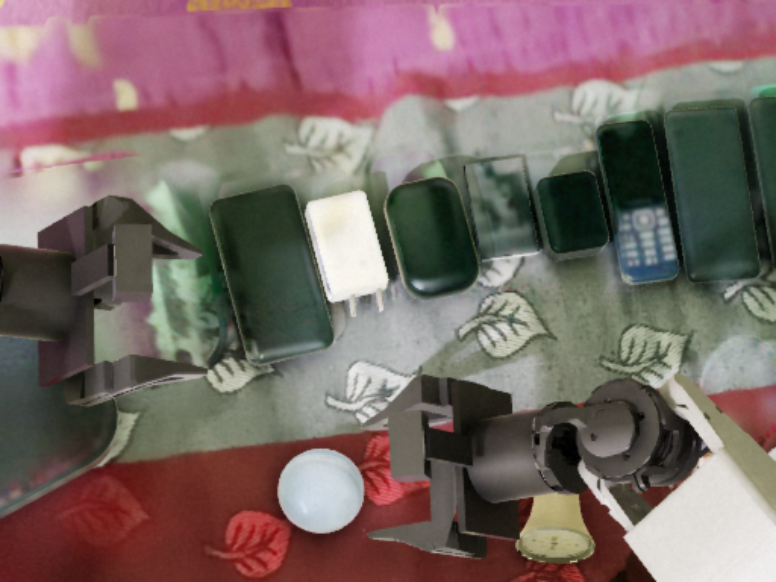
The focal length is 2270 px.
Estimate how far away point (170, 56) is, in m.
1.706
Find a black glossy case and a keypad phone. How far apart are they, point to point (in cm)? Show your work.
Black glossy case: pixel (441, 228), depth ≈ 166.1 cm
Keypad phone: pixel (632, 191), depth ≈ 170.1 cm
Gap in the image plane ≈ 14.7 cm
Depth gap = 170.1 - 166.1 = 4.0 cm
Total distance = √(gap in the image plane² + depth gap²) = √(14.7² + 4.0²) = 15.2 cm
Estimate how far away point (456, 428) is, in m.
1.521
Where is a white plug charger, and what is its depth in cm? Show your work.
Location: (332, 228)
Opposite edges: (333, 196), (359, 295)
Size in the image = √((359 - 333)² + (295 - 196)²) = 102 px
Actual size ≈ 7.5 cm
Distance from the camera = focal length · actual size / size in the image = 2270 · 7.5 / 102 = 166.9 cm
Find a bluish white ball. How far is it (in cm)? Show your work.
Location: (312, 499)
Opposite edges: (277, 491), (363, 491)
Size in the image = 363 - 277 = 86 px
Actual size ≈ 6.1 cm
Distance from the camera = focal length · actual size / size in the image = 2270 · 6.1 / 86 = 161.0 cm
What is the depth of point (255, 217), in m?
1.662
